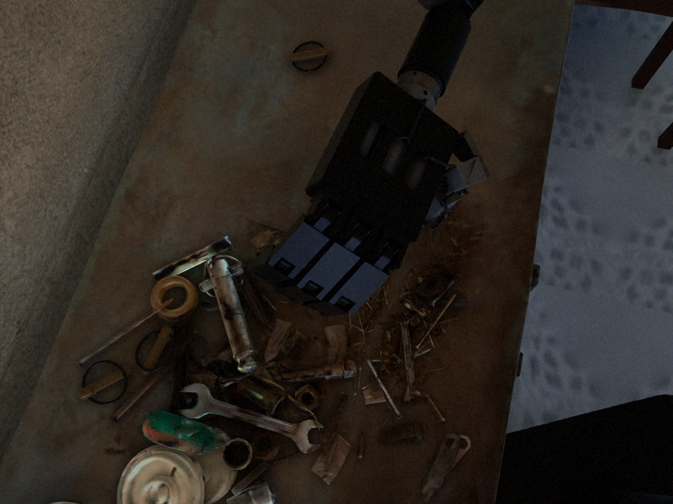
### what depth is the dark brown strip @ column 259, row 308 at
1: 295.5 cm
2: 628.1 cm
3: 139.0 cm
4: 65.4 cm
4

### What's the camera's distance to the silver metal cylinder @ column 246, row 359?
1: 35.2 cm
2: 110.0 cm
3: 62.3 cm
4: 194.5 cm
3

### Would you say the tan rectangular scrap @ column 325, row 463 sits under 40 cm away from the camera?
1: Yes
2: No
2

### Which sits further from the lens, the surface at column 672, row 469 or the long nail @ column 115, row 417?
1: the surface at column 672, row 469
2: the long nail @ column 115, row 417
1

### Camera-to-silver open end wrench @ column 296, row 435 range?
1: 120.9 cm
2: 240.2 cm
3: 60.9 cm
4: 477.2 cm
3

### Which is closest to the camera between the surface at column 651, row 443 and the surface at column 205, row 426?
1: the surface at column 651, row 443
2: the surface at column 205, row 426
2

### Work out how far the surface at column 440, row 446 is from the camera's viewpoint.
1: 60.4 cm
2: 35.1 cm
1

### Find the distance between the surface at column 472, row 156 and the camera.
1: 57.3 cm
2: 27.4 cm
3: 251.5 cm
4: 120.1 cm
1

